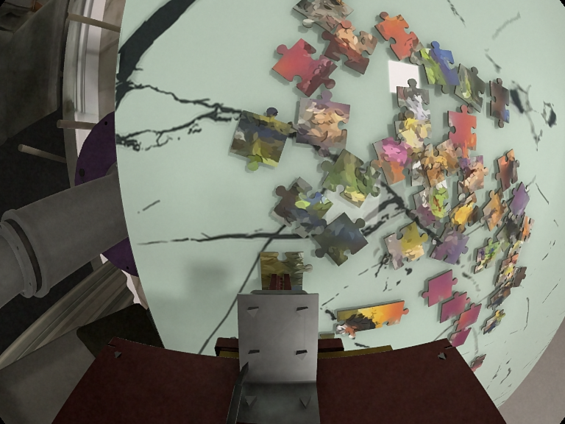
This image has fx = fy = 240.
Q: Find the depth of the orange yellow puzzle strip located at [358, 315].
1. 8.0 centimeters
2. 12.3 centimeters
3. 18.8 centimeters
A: 3.
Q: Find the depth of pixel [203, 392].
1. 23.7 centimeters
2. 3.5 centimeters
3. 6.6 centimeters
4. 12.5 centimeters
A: 3.
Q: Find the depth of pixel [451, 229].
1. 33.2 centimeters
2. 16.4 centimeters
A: 2.
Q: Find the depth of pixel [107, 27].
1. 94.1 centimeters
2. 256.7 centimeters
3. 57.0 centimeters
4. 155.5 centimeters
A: 3.
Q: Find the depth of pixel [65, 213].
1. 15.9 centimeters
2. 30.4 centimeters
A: 2.
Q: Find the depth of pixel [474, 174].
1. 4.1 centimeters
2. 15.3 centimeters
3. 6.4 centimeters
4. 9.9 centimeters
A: 2.
